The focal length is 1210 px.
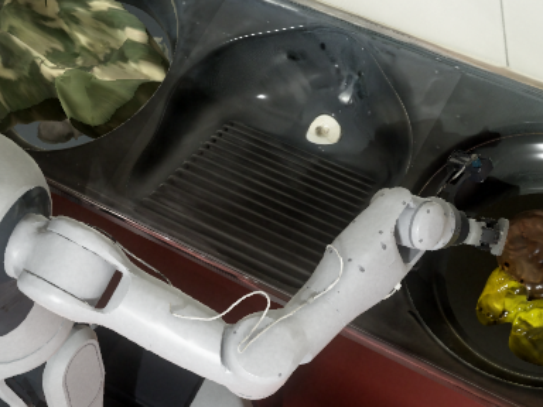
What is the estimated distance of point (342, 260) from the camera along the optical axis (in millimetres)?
1715

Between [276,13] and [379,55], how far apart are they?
0.214 metres

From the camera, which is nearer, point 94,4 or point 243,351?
point 243,351

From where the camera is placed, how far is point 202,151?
2170 mm

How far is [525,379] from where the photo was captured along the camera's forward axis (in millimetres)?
1882

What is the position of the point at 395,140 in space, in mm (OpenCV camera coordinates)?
(216, -110, 2118)

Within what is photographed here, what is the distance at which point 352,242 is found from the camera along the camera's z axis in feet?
5.674

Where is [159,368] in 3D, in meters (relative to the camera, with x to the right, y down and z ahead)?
(-0.250, 0.366, 2.694)

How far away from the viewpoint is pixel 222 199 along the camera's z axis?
2.093 metres

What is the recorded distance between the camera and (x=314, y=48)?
2.184 meters

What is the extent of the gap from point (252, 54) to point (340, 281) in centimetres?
64.1

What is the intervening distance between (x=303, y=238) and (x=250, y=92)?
358 mm

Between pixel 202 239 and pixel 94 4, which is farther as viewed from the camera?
pixel 94 4

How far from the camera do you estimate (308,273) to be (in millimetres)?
1976

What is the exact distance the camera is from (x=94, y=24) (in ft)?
7.406

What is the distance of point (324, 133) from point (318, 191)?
156 mm

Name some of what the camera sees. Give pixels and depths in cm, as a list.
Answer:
- washboard basin (266,208): 207.5 cm
- white drain plug (335,137): 219.7 cm

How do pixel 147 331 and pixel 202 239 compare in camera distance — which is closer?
pixel 147 331
